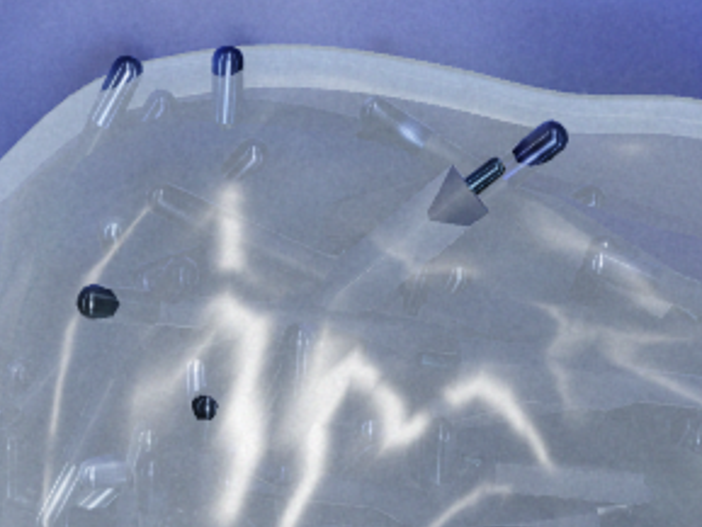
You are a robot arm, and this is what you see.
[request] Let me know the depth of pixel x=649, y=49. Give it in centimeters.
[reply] ~22.3 centimeters.
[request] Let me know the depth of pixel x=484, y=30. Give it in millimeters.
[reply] ~223 millimeters.
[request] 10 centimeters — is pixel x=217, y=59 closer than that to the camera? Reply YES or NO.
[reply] NO.
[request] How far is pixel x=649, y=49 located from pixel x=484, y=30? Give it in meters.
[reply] ~0.021 meters.
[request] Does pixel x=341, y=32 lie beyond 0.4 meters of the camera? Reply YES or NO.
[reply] NO.
